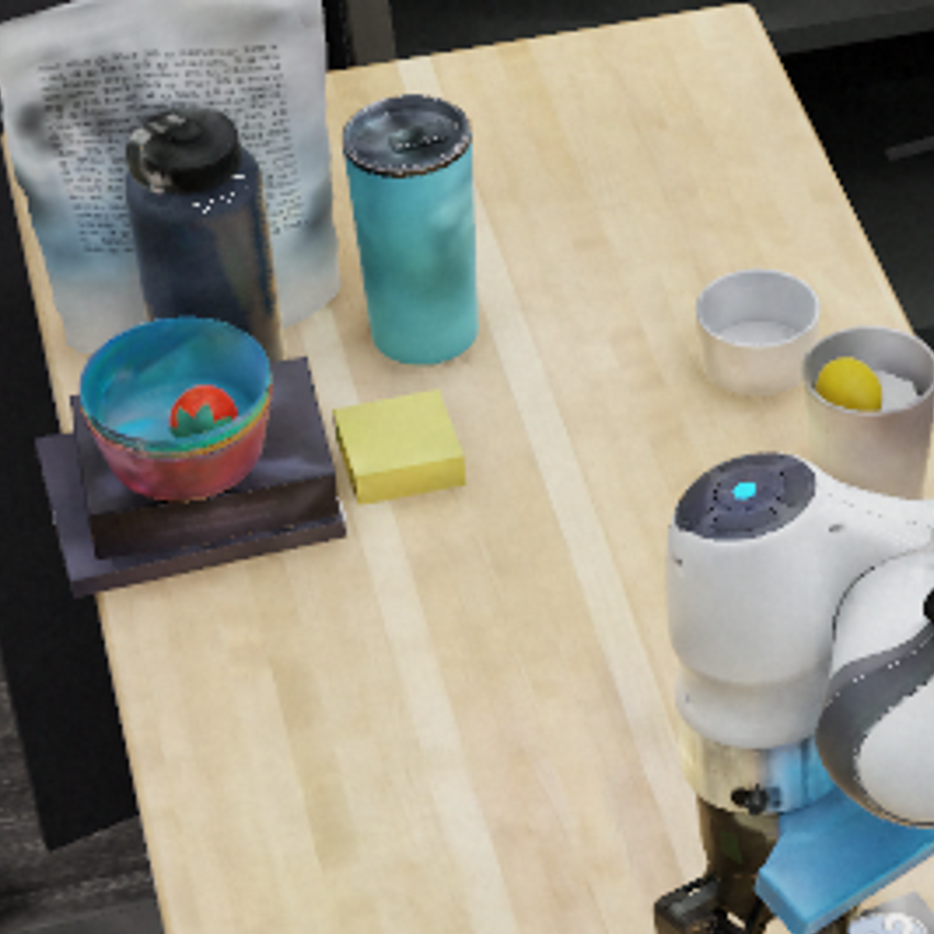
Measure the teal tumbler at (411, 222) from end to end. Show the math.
Real span ≈ 19.0 cm
Endpoints: (405, 94), (419, 366)
Span in the image = √((419 − 405)² + (366 − 94)²) = 272 px
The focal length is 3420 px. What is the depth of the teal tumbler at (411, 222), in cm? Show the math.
Depth = focal length × real span ÷ span in the image = 3420 × 19.0 ÷ 272 = 238.9 cm
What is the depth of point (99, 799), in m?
3.394
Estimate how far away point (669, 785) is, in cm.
211.9
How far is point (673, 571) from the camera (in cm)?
167.2
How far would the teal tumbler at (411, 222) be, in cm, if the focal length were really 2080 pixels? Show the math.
Depth = focal length × real span ÷ span in the image = 2080 × 19.0 ÷ 272 = 145.3 cm
